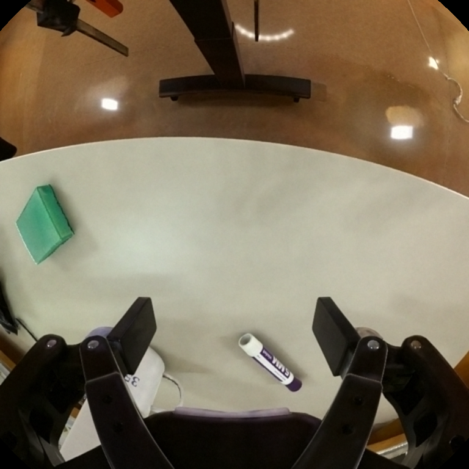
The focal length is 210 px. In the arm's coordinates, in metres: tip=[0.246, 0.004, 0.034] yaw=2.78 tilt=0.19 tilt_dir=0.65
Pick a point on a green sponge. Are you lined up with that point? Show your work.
Green sponge: pixel (41, 232)
Spot straight below the gripper: (240, 259)
Offset right in the picture ≈ -0.201 m
Offset up in the picture ≈ 0.022 m
Picture right, in the arm's axes = (cos(yaw), sin(yaw)) = (cos(2.78), sin(2.78)) = (-0.935, 0.354)
Picture up, in the arm's axes = (-sin(yaw), cos(yaw)) = (-0.354, -0.935)
Move = offset right × picture right + offset up × picture up = -0.201 × (-0.935, 0.354) + 0.022 × (-0.354, -0.935) = (0.180, -0.092) m
New position = tip + move = (0.246, 0.004) + (0.180, -0.092) = (0.426, -0.088) m
Length of the move = √(0.180² + (-0.092)²) = 0.202 m
Lined up (within 0.02 m)? 0.202 ≥ 0.02, so no
